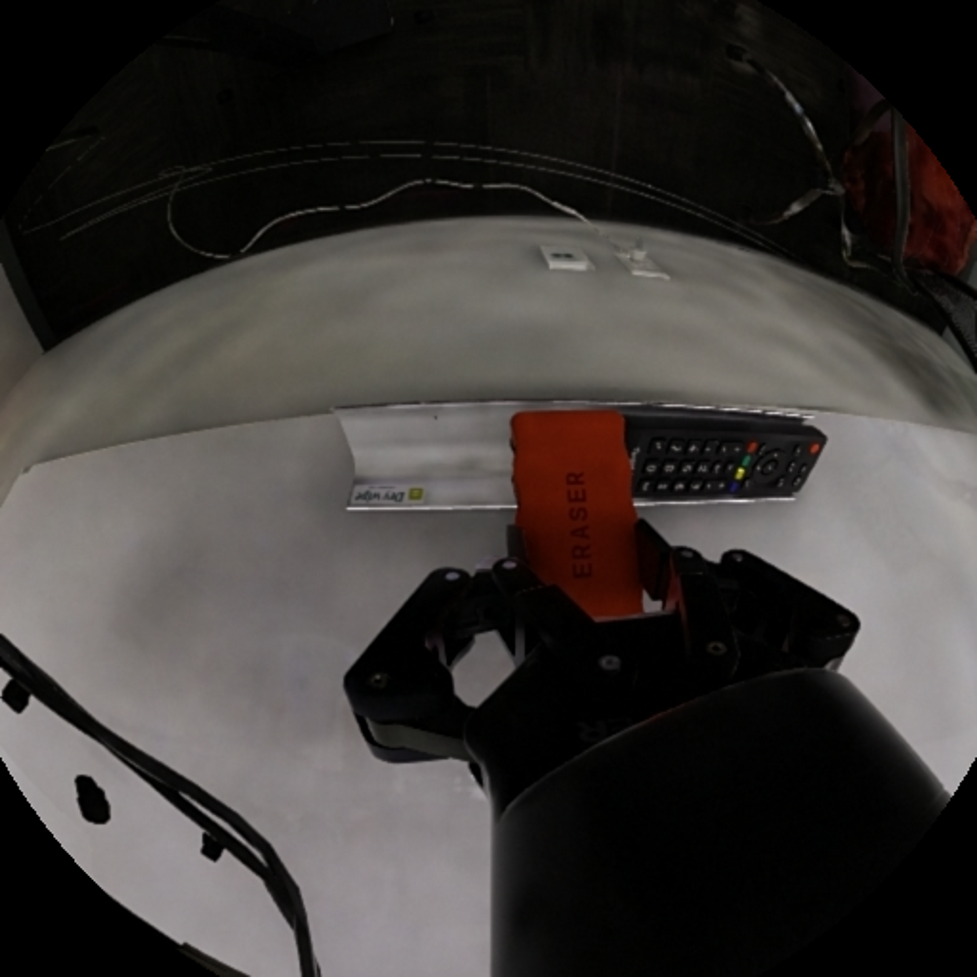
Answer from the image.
Q1. Side offset from my fingertips to the black remote control seen at (661,464) (mm)?
A1. right 57 mm

Q2. Robot self-check: advance 20 mm in gripper direction; still short of the black remote control seen at (661,464)? Return a boolean.
A2. true

Q3. Give the up/down error between the gripper's forward axis and the black remote control seen at (661,464), measured in the wrist camera view. Give it in mm.
A3. up 26 mm

